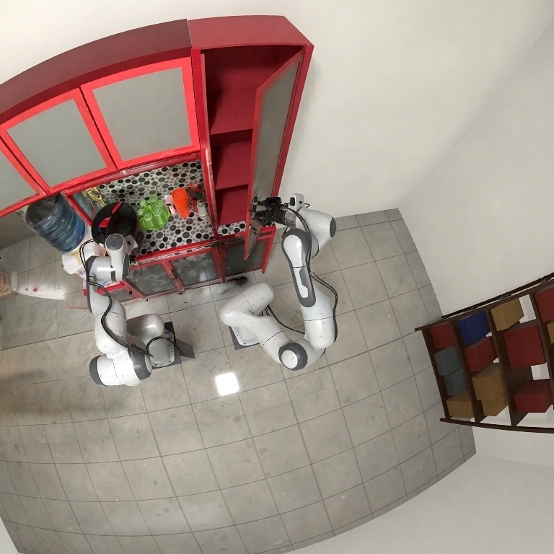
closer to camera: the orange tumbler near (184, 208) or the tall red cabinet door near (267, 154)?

Between the orange tumbler near (184, 208) and the tall red cabinet door near (267, 154), the lens is nearest to the tall red cabinet door.

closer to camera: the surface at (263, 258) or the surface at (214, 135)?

Between the surface at (263, 258) and the surface at (214, 135), the lens is nearest to the surface at (214, 135).

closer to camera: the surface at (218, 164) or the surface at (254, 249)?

Between the surface at (218, 164) and the surface at (254, 249), the lens is nearest to the surface at (218, 164).

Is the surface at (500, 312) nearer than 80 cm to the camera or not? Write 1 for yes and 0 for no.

0

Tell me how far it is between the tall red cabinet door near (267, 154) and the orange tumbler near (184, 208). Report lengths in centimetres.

Going straight from the tall red cabinet door near (267, 154) to the orange tumbler near (184, 208) covers 77 cm.

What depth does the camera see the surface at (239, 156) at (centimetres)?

The depth at the surface at (239, 156) is 137 cm.

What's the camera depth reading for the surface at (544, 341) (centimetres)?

From the lens, the surface at (544, 341) is about 109 cm away.

